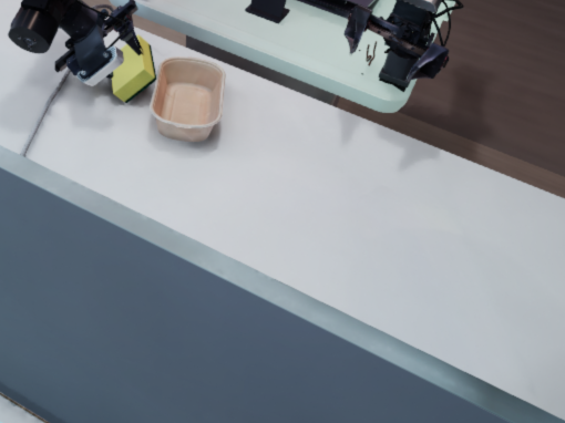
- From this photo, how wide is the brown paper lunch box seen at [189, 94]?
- Just about 11.2 centimeters.
